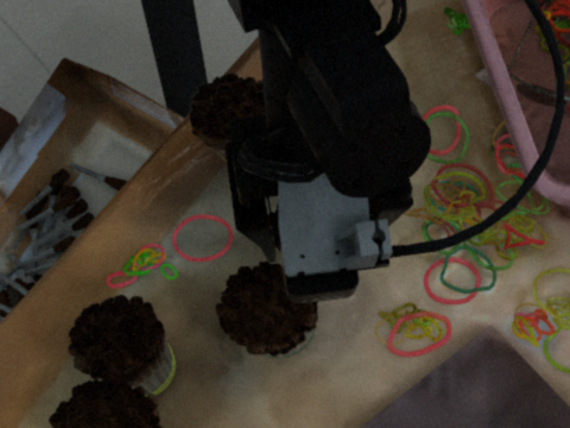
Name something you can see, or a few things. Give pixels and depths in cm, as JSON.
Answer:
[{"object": "coloured rubber bands", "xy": [455, 213], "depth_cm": 76.9}]

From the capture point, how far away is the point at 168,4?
120.1 cm

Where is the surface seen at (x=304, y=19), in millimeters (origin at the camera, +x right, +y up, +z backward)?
(10, 100, -551)

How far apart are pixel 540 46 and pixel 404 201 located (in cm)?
24.6

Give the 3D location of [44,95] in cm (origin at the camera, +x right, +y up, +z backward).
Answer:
(-21.9, 10.8, -97.2)

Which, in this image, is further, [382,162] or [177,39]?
[177,39]

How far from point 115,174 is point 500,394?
0.431 metres

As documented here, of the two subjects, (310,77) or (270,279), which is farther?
(270,279)

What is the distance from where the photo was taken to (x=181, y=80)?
1.330 meters

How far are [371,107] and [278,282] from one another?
20.6 centimetres

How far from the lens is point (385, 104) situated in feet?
1.695

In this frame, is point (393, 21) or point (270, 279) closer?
point (393, 21)

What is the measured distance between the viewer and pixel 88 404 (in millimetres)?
658

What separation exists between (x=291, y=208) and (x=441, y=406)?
0.178 metres

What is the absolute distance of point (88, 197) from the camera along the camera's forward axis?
3.183 feet

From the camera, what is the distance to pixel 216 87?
30.19 inches

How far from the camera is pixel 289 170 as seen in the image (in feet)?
1.794

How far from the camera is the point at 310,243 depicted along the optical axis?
0.613 metres
